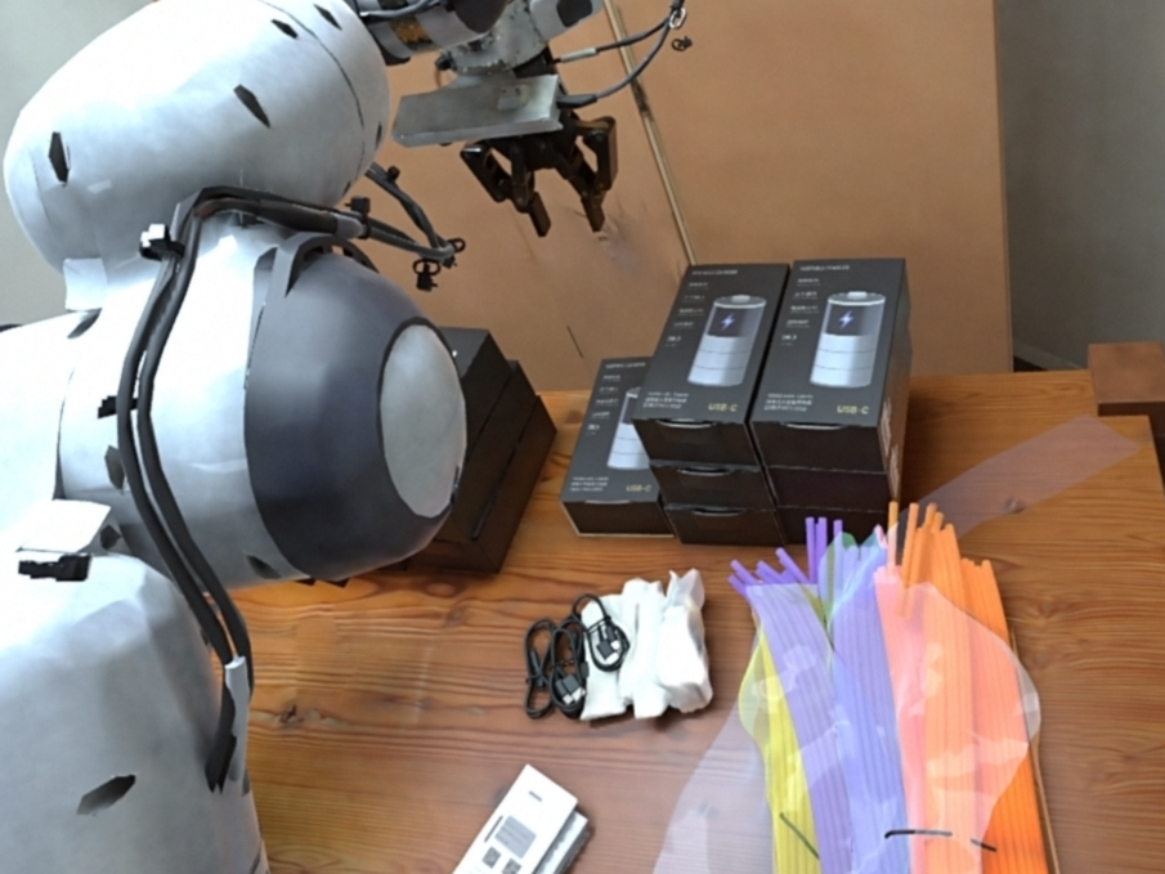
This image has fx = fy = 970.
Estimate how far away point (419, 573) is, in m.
0.982
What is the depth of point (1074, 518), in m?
0.833
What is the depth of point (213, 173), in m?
0.337
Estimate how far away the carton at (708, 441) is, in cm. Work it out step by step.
Actual span ≈ 9.6 cm
Edge pixels: (641, 437), (750, 444)
Span in the image = sqrt((750 - 641)^2 + (444 - 437)^2) = 109 px
Distance from the camera = focal length * actual span / span in the image = 970 * 9.6 / 109 = 85.4 cm
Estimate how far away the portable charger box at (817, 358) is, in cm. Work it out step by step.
Actual span ≈ 11.3 cm
Edge pixels: (769, 352), (901, 371)
Span in the image = sqrt((901 - 769)^2 + (371 - 352)^2) = 133 px
Distance from the camera = focal length * actual span / span in the image = 970 * 11.3 / 133 = 82.4 cm
